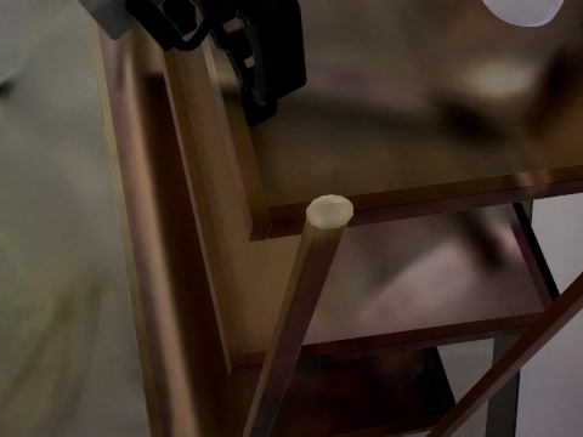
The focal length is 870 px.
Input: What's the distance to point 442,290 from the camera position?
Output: about 75.1 cm
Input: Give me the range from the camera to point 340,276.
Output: about 74.0 cm
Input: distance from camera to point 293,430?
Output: about 94.8 cm
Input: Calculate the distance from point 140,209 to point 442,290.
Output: about 44.3 cm
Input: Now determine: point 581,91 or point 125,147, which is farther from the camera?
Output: point 125,147
